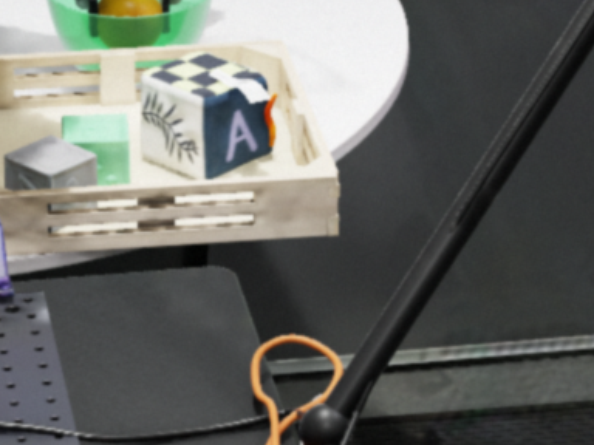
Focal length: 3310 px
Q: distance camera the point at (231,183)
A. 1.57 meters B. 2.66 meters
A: B.
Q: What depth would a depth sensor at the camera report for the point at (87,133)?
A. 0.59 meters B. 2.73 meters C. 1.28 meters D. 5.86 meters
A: B.
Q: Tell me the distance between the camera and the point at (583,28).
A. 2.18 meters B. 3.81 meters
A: A.
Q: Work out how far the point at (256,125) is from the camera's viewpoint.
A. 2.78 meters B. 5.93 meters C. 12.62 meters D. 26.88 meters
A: A.
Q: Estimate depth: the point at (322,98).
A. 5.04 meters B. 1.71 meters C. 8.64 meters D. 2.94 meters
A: D.
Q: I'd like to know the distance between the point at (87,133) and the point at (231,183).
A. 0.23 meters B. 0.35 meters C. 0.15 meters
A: C.
